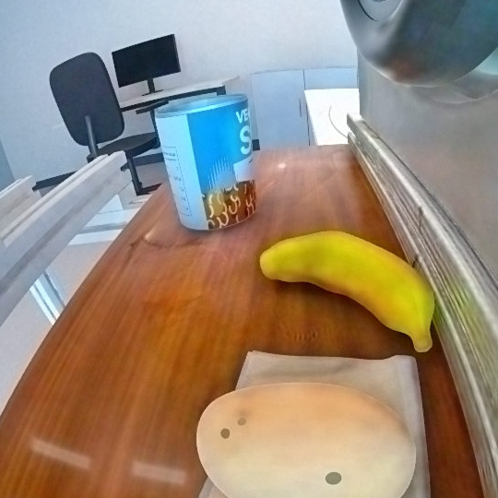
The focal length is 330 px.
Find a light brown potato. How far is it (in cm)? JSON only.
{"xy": [269, 426], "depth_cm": 6.9}
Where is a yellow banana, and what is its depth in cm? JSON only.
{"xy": [407, 311], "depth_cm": 11.8}
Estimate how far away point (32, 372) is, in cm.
13.1
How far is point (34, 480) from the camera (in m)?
0.086
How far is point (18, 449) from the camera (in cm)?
9.6
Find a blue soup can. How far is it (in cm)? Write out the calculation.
Position in the image: (204, 197)
Edges: (167, 172), (252, 155)
Size in pixels = √((252 - 167)² + (172 - 155)²) = 87 px
True size ≈ 5.8 cm
Depth = focal length × true size / size in pixels = 330 × 5.8 / 87 = 22.0 cm
